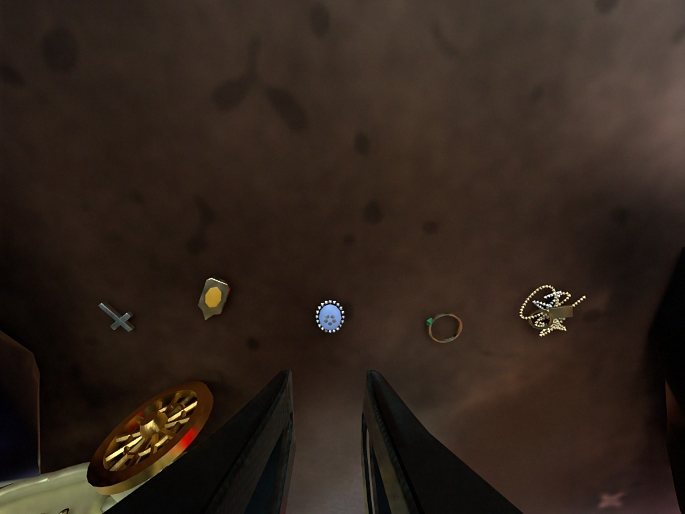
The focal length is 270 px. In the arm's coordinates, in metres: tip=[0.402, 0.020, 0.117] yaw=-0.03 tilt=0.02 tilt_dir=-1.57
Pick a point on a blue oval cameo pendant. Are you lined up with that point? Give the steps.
Blue oval cameo pendant: pixel (326, 316)
Where the gripper would land: (331, 302)
Error right in the picture ≈ -0.003 m
Error up in the picture ≈ -0.007 m
Picture right, in the arm's axes = (cos(yaw), sin(yaw)) = (cos(-0.03), sin(-0.03)) = (1.000, -0.030)
Picture up, in the arm's axes = (-sin(yaw), cos(yaw)) = (0.030, 1.000)
Move = error right × picture right + error up × picture up = -0.003 × (1.000, -0.030) + (-0.007) × (0.030, 1.000) = (-0.003, -0.007) m
Goal = tip + move = (0.402, 0.020) + (-0.003, -0.007) = (0.399, 0.013) m
Length of the move = √((-0.003)² + (-0.007)²) = 0.008 m
Lined up (within 0.02 m)? 0.008 < 0.02, so yes
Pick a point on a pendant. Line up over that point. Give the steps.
Pendant: pixel (217, 300)
Where the gripper would land: (331, 302)
Error right in the picture ≈ -0.058 m
Error up in the picture ≈ 0.002 m
Picture right, in the arm's axes = (cos(yaw), sin(yaw)) = (cos(-0.03), sin(-0.03)) = (1.000, -0.030)
Picture up, in the arm's axes = (-sin(yaw), cos(yaw)) = (0.030, 1.000)
Move = error right × picture right + error up × picture up = -0.058 × (1.000, -0.030) + 0.002 × (0.030, 1.000) = (-0.058, 0.004) m
Goal = tip + move = (0.402, 0.020) + (-0.058, 0.004) = (0.344, 0.024) m
Length of the move = √((-0.058)² + 0.004²) = 0.058 m
Lined up before the move (within 0.02 m)? 0.058 ≥ 0.02, so no
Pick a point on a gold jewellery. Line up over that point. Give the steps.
Gold jewellery: pixel (565, 309)
Where the gripper would land: (331, 302)
Error right in the picture ≈ 0.120 m
Error up in the picture ≈ -0.001 m
Picture right, in the arm's axes = (cos(yaw), sin(yaw)) = (cos(-0.03), sin(-0.03)) = (1.000, -0.030)
Picture up, in the arm's axes = (-sin(yaw), cos(yaw)) = (0.030, 1.000)
Move = error right × picture right + error up × picture up = 0.120 × (1.000, -0.030) + (-0.001) × (0.030, 1.000) = (0.120, -0.005) m
Goal = tip + move = (0.402, 0.020) + (0.120, -0.005) = (0.522, 0.015) m
Length of the move = √(0.120² + (-0.005)²) = 0.120 m
Lined up before the move (within 0.02 m)? 0.120 ≥ 0.02, so no
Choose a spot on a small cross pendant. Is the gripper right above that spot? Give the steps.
Small cross pendant: pixel (106, 307)
Where the gripper would land: (331, 302)
Error right in the picture ≈ -0.116 m
Error up in the picture ≈ -0.001 m
Picture right, in the arm's axes = (cos(yaw), sin(yaw)) = (cos(-0.03), sin(-0.03)) = (1.000, -0.030)
Picture up, in the arm's axes = (-sin(yaw), cos(yaw)) = (0.030, 1.000)
Move = error right × picture right + error up × picture up = -0.116 × (1.000, -0.030) + (-0.001) × (0.030, 1.000) = (-0.116, 0.002) m
Goal = tip + move = (0.402, 0.020) + (-0.116, 0.002) = (0.286, 0.022) m
Length of the move = √((-0.116)² + 0.002²) = 0.116 m
Lined up (within 0.02 m)? 0.116 ≥ 0.02, so no
